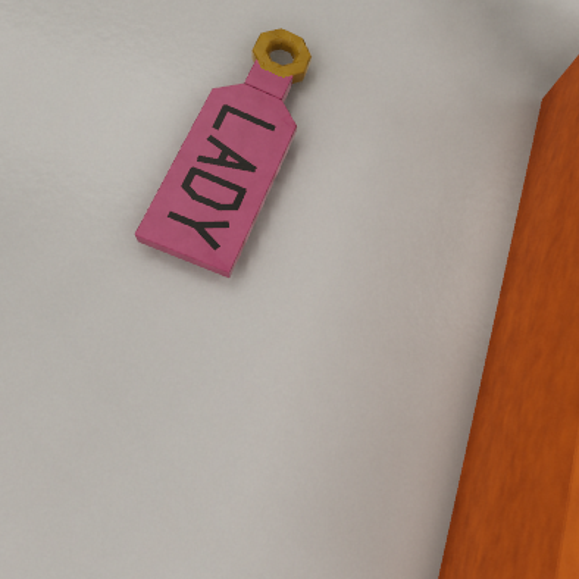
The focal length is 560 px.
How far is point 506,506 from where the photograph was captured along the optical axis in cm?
9.5

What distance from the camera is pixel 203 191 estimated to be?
0.436 feet

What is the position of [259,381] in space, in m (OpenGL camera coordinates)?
(-0.006, -0.021, -0.125)

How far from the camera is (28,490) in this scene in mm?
115

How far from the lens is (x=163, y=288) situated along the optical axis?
130 millimetres

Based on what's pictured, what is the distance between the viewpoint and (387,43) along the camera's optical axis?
15.7 cm

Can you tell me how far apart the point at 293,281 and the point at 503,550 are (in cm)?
7.3

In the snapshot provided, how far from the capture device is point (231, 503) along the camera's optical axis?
0.382 ft

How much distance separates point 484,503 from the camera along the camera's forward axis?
0.104 meters

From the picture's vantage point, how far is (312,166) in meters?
0.143

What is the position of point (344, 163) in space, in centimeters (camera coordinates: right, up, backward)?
(1.5, 3.2, -14.4)

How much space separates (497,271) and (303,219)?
0.051m

